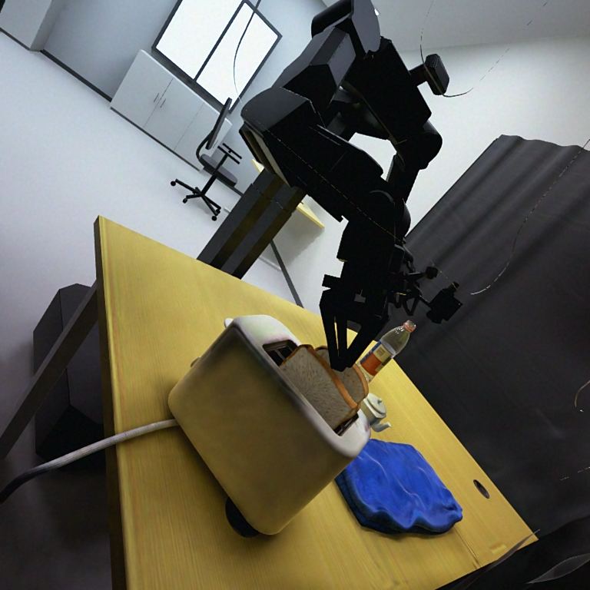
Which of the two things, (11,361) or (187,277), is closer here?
(187,277)

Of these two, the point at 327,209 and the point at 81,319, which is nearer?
the point at 327,209

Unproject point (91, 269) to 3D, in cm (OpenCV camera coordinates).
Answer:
(-105.8, -13.3, 188.7)

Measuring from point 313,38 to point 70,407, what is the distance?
104.5cm

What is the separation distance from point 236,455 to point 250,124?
0.460 meters

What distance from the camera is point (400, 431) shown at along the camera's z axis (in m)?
0.962

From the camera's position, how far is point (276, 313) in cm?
102.4

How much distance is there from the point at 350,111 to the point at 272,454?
3.073 ft

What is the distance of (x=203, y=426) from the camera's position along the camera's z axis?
17.71 inches

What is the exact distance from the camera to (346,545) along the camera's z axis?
1.687ft

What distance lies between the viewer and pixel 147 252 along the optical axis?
79.6cm

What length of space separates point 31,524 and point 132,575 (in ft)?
2.824

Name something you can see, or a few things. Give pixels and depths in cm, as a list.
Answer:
- toaster power cord (89,449): 37.3 cm
- blue towel (376,495): 59.5 cm
- clear water bottle (386,352): 101.6 cm

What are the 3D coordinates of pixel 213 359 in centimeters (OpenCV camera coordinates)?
(-10.1, 8.0, 44.9)

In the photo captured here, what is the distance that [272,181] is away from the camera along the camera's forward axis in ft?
3.420

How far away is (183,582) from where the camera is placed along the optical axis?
33.9 cm

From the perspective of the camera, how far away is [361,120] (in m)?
1.051

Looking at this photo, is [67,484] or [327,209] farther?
[67,484]
